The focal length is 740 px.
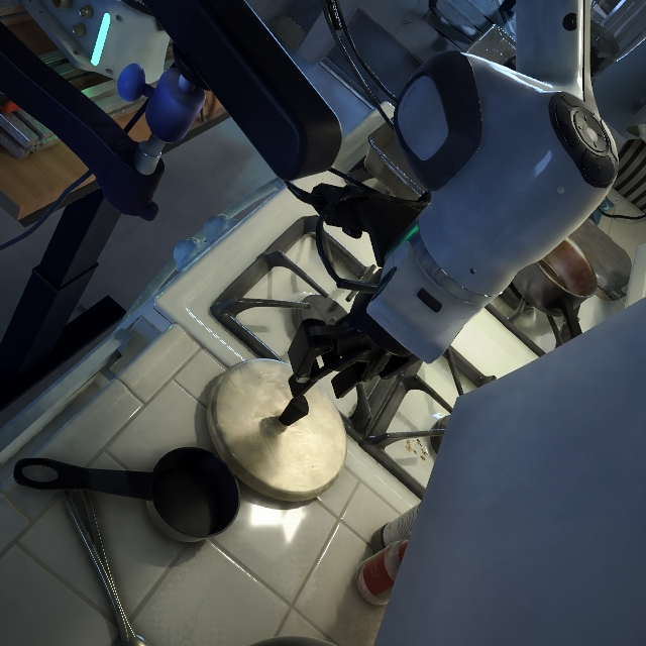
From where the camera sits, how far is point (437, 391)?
3.377 ft

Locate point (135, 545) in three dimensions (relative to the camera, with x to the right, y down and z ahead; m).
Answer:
(-0.159, 0.189, 0.632)

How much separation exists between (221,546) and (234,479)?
0.197 feet

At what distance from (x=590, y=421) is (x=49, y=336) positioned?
4.273ft

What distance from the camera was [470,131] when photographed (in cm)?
51.7

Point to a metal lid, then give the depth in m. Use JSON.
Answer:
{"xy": [267, 460], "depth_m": 0.729}

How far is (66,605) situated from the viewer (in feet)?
1.89

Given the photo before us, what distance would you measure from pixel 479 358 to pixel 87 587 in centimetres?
66.0

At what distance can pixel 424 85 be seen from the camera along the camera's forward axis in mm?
551

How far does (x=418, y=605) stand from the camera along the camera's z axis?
1.393ft

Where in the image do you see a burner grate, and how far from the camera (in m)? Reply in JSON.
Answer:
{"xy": [221, 309], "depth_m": 0.832}

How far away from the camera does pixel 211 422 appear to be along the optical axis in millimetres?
728

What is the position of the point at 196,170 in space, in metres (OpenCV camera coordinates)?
(-0.415, -0.501, 2.435)

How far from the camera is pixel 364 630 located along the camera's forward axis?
0.70 m

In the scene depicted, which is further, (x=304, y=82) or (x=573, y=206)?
(x=573, y=206)

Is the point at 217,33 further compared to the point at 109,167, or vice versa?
the point at 109,167

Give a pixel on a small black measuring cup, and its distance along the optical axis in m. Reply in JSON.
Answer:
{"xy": [192, 489], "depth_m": 0.687}

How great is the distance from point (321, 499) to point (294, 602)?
11.4cm

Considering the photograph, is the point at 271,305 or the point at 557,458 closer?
the point at 557,458

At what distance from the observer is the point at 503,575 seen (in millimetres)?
373
